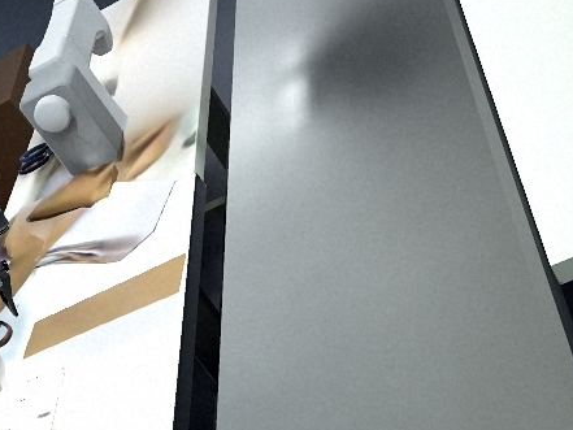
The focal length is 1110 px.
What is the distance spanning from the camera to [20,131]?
3743mm

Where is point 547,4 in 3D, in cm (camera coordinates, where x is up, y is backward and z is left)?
(38.5, -206.1, -47.8)

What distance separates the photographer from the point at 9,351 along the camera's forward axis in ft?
6.817

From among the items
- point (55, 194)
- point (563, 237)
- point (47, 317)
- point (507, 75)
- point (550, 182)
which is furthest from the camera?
point (55, 194)

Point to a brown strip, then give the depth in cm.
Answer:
[20,264], 231.4 cm

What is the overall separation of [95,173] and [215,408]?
574 millimetres

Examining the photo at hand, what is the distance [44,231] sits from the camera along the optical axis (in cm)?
236.3

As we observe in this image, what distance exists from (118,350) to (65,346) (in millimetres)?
141

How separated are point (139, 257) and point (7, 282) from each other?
248 millimetres

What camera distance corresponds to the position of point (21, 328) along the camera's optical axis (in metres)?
2.123

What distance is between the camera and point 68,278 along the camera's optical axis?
2.179m

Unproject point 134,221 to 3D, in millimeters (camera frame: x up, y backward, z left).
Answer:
(-13, -2200, 301)

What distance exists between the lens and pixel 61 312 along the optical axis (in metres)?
2.084

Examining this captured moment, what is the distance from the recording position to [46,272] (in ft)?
7.370

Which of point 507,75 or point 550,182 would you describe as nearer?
point 550,182

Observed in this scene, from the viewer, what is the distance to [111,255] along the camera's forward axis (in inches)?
84.64

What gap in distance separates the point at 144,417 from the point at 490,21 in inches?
39.12

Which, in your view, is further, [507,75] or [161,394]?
[507,75]
